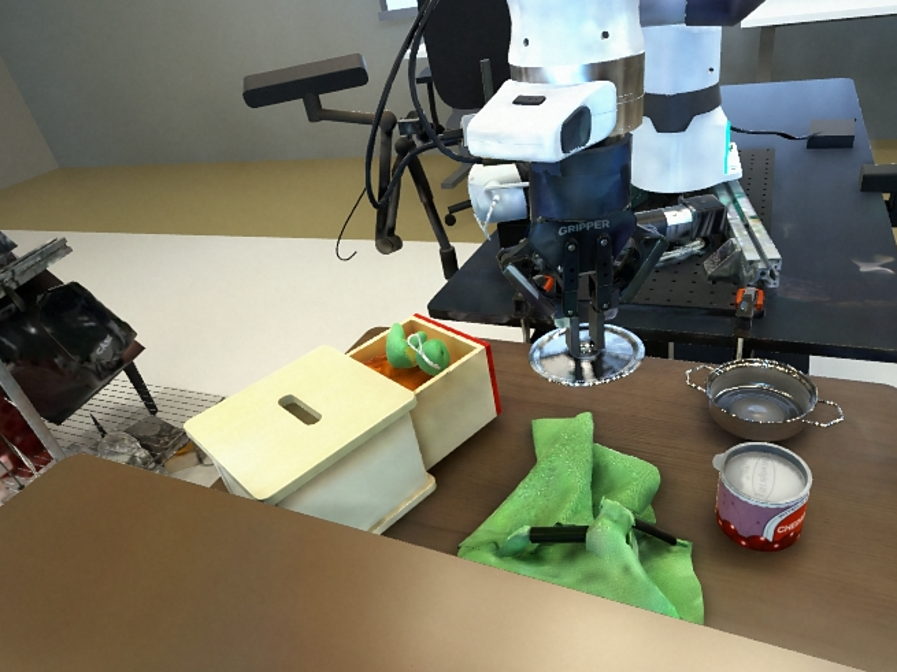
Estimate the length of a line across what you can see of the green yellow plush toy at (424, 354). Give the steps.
Actual size ≈ 6.5 cm
Edge pixels: (386, 341), (449, 363)
Size in the image = √((449 − 386)² + (363 − 341)²) = 67 px
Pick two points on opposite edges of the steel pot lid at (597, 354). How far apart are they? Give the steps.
Actual size ≈ 9.8 cm
Edge pixels: (528, 354), (644, 354)
Size in the image = 644 − 528 = 116 px
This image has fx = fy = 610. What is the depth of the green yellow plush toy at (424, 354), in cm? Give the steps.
Depth = focal length × actual size / size in the image = 610 × 6.5 / 67 = 59.2 cm
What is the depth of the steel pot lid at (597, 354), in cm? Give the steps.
Depth = focal length × actual size / size in the image = 610 × 9.8 / 116 = 51.5 cm
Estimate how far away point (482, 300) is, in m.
0.866
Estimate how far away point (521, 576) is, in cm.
34.0
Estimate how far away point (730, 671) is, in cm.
28.3
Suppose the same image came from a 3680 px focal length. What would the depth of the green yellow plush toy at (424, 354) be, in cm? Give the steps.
Depth = focal length × actual size / size in the image = 3680 × 6.5 / 67 = 357.0 cm
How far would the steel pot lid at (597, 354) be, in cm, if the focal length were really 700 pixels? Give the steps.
Depth = focal length × actual size / size in the image = 700 × 9.8 / 116 = 59.1 cm
